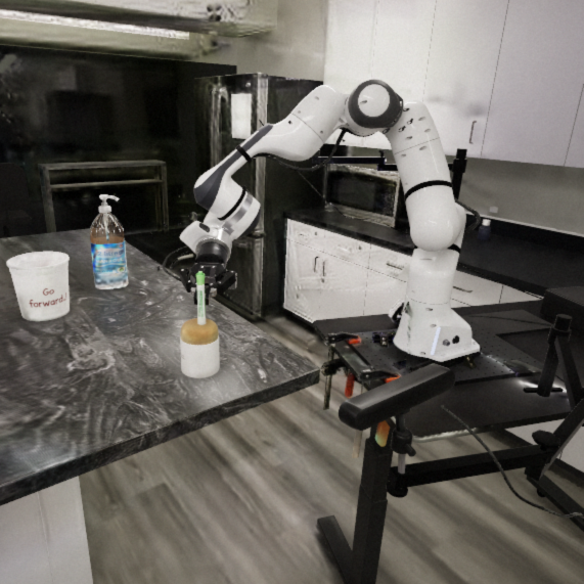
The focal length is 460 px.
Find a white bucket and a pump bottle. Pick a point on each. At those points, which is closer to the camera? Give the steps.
White bucket: at (41, 294), depth ≈ 125.6 cm
Pump bottle: at (111, 271), depth ≈ 150.6 cm
Depths: 125.6 < 150.6
Closer: white bucket
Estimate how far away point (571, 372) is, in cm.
93.1
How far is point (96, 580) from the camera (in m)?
1.60
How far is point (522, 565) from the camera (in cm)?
169.8
